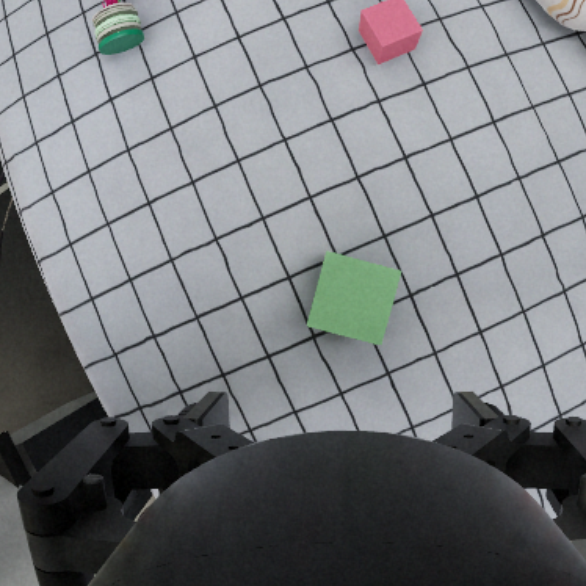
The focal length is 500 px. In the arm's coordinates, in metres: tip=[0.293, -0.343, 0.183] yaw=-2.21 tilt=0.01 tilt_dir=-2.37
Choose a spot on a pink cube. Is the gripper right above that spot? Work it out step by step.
Pink cube: at (390, 41)
Spot straight below the gripper: (336, 340)
Offset right in the image ≈ 0.039 m
Offset up in the image ≈ 0.214 m
Image right, in the arm's axes = (cos(yaw), sin(yaw)) = (cos(-2.21), sin(-2.21)) = (-0.597, -0.803)
Image up, in the arm's axes = (-sin(yaw), cos(yaw)) = (0.803, -0.597)
Move = offset right × image right + offset up × image up = 0.039 × (-0.597, -0.803) + 0.214 × (0.803, -0.597) = (0.149, -0.159) m
Goal = tip + move = (0.293, -0.343) + (0.149, -0.159) = (0.442, -0.502) m
Distance to move = √(0.149² + (-0.159)²) = 0.218 m
Lined up (within 0.02 m)? 0.218 ≥ 0.02, so no
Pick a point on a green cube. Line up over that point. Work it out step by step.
Green cube: at (343, 292)
Spot straight below the gripper: (336, 340)
Offset right in the image ≈ 0.004 m
Offset up in the image ≈ 0.039 m
Image right, in the arm's axes = (cos(yaw), sin(yaw)) = (cos(-2.21), sin(-2.21)) = (-0.597, -0.803)
Image up, in the arm's axes = (-sin(yaw), cos(yaw)) = (0.803, -0.597)
Move = offset right × image right + offset up × image up = 0.004 × (-0.597, -0.803) + 0.039 × (0.803, -0.597) = (0.029, -0.026) m
Goal = tip + move = (0.293, -0.343) + (0.029, -0.026) = (0.322, -0.369) m
Distance to move = √(0.029² + (-0.026)²) = 0.039 m
Lined up before moving (within 0.02 m)? 0.039 ≥ 0.02, so no
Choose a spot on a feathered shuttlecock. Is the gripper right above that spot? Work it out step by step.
Feathered shuttlecock: at (110, 24)
Spot straight below the gripper: (336, 340)
Offset right in the image ≈ -0.171 m
Offset up in the image ≈ 0.239 m
Image right, in the arm's axes = (cos(yaw), sin(yaw)) = (cos(-2.21), sin(-2.21)) = (-0.597, -0.803)
Image up, in the arm's axes = (-sin(yaw), cos(yaw)) = (0.803, -0.597)
Move = offset right × image right + offset up × image up = -0.171 × (-0.597, -0.803) + 0.239 × (0.803, -0.597) = (0.294, -0.005) m
Goal = tip + move = (0.293, -0.343) + (0.294, -0.005) = (0.587, -0.348) m
Distance to move = √(0.294² + (-0.005)²) = 0.294 m
Lined up (within 0.02 m)? 0.294 ≥ 0.02, so no
